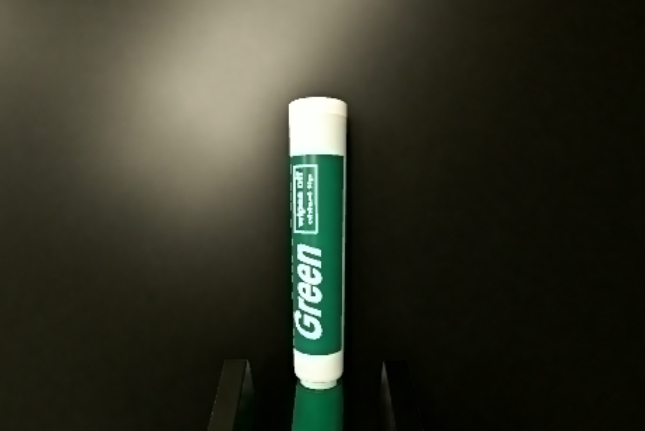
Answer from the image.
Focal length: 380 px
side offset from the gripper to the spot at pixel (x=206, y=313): Left by 4.1 cm.
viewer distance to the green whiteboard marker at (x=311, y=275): 12.2 cm.
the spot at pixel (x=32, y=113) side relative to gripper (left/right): Left.
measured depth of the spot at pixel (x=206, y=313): 14.3 cm.
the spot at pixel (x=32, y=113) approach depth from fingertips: 5.9 cm.
